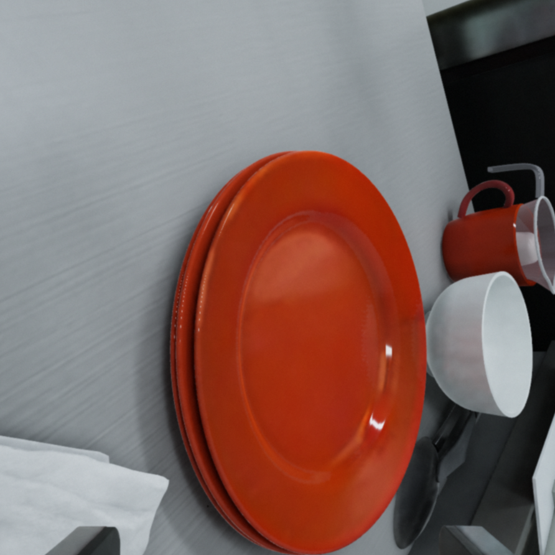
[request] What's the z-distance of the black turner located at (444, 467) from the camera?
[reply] Roughly 52.2 centimeters
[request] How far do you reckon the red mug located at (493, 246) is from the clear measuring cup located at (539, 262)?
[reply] Roughly 4.4 centimeters
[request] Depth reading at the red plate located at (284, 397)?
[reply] Roughly 36.4 centimeters
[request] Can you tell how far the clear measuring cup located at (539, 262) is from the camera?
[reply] Roughly 53.8 centimeters
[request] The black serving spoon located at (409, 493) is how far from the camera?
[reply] Roughly 49.2 centimeters
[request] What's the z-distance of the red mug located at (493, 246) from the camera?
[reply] Roughly 56.1 centimeters
